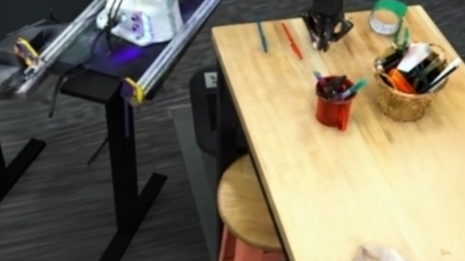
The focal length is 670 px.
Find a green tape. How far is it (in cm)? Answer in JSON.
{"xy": [384, 30], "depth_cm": 178.8}
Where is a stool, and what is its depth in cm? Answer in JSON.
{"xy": [249, 246], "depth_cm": 164.3}
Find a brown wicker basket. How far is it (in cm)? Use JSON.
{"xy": [406, 107], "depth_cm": 148.3}
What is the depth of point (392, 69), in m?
1.47
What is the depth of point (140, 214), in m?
2.46
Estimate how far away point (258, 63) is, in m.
1.63
